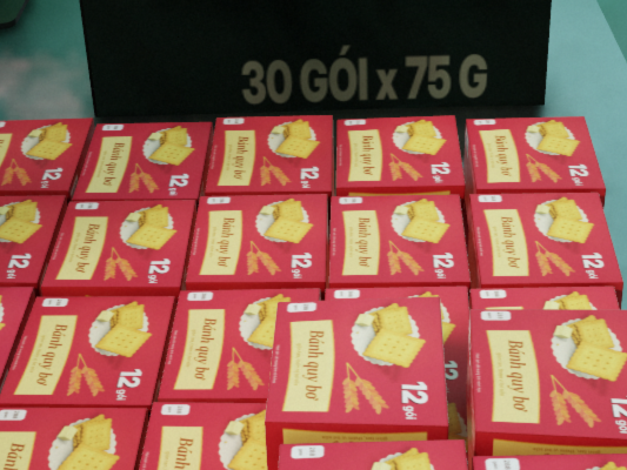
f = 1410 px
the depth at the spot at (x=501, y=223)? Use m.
The camera is 0.957 meters from the spot at (x=501, y=223).
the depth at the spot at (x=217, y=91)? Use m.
The camera is 1.335 meters from the spot at (x=217, y=91).
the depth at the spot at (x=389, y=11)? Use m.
The camera is 1.287 meters from the spot at (x=389, y=11).
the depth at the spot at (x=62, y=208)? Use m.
The camera is 0.999 meters from the spot at (x=62, y=208).
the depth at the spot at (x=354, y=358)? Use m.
The camera is 0.744 meters from the spot at (x=354, y=358).
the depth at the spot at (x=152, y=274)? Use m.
The camera is 0.923 meters from the spot at (x=152, y=274).
